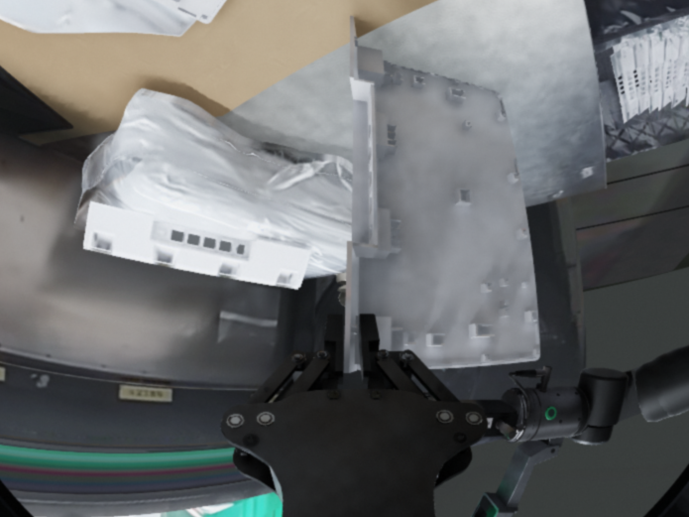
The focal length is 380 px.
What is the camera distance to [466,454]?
12.6 cm

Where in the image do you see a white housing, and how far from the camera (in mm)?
(456, 291), 226 mm

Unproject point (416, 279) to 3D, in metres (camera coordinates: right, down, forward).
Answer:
(0.043, 0.013, 0.221)

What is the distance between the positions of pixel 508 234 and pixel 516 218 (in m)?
0.016

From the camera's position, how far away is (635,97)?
52.8 centimetres

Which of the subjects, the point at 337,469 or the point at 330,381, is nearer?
the point at 337,469

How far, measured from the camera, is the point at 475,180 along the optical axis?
0.825 ft

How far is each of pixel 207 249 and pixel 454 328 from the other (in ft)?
0.776

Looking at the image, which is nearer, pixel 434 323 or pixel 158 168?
pixel 434 323

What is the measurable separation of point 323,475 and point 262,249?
277 mm

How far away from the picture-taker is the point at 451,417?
11.8 centimetres

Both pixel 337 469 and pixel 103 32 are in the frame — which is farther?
pixel 103 32

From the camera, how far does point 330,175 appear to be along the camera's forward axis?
1.220 ft

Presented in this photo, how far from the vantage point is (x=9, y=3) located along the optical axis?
0.485ft

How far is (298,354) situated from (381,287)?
7.8 cm

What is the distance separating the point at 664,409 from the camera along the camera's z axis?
255 mm

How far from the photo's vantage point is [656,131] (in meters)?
0.578

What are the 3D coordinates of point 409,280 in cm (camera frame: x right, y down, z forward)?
(3.8, 1.3, 22.0)
